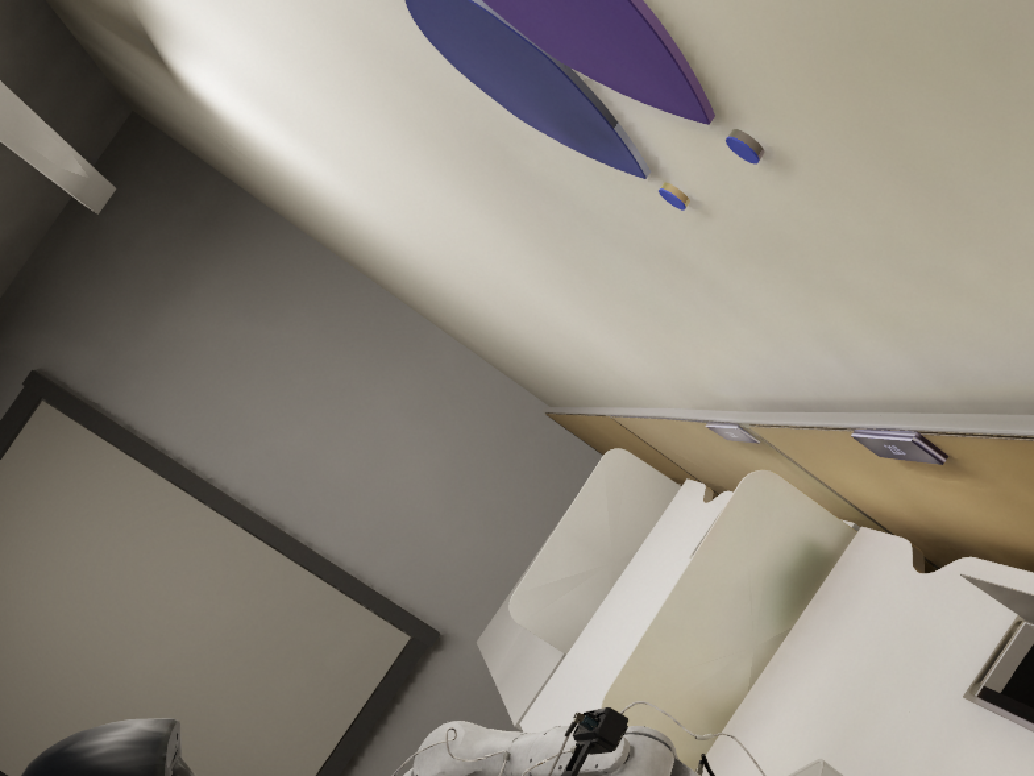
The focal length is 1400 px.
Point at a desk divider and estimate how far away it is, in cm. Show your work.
Pixel: (743, 557)
Opposite edges: (676, 582), (776, 649)
Apparent size = √((776 − 676)² + (649 − 582)²) = 120 px
Actual size ≈ 21.5 cm
Depth = focal length × actual size / apparent size = 1400 × 21.5 / 120 = 250.8 cm
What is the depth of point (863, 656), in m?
2.100
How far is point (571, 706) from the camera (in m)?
3.406
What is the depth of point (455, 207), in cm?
249.8
